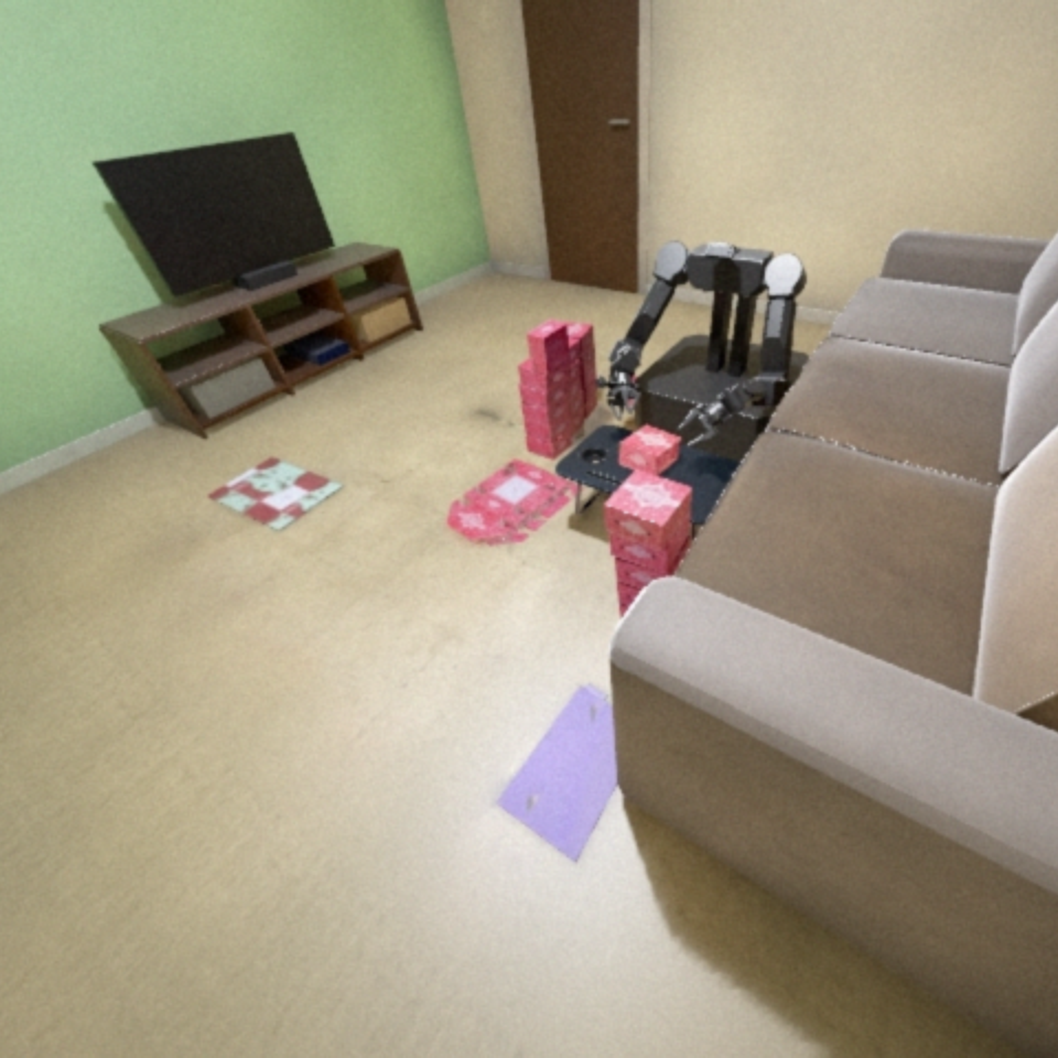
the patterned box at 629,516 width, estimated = 0.5ft
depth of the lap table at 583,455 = 5.7ft
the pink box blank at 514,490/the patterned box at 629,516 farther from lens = the pink box blank
